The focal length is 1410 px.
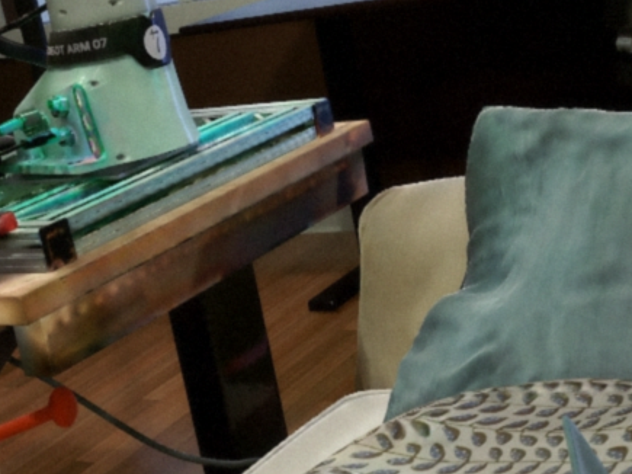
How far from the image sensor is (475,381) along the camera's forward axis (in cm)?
126.5

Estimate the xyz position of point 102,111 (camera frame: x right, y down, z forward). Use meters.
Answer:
(-0.214, -0.126, 1.409)

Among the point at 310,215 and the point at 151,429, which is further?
the point at 151,429

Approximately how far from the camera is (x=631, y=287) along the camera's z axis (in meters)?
1.197

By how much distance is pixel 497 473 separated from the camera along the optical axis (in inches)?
37.41

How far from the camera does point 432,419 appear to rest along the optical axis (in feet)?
3.410

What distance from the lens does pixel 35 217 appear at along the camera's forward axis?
4.337ft

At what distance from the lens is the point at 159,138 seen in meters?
1.426

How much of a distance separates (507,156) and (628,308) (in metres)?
0.257

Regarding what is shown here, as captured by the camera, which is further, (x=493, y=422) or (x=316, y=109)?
(x=316, y=109)

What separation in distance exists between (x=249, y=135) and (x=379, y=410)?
32.8cm

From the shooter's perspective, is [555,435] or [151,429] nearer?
[555,435]

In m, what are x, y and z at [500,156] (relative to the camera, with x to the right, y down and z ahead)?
(0.184, -0.080, 1.400)

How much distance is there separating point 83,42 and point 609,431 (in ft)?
2.295

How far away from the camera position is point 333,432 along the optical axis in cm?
139.4

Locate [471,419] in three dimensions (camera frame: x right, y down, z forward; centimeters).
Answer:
(11.4, 13.4, 103.2)

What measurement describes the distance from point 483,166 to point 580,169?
0.142 meters

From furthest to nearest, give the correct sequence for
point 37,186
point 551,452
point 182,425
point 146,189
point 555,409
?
point 182,425, point 37,186, point 146,189, point 555,409, point 551,452

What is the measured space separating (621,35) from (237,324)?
54.5cm

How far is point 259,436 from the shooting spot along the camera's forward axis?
1.506 meters

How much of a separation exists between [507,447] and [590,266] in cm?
29.3

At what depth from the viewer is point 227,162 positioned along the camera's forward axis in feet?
4.930

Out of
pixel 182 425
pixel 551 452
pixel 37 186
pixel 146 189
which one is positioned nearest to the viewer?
pixel 551 452
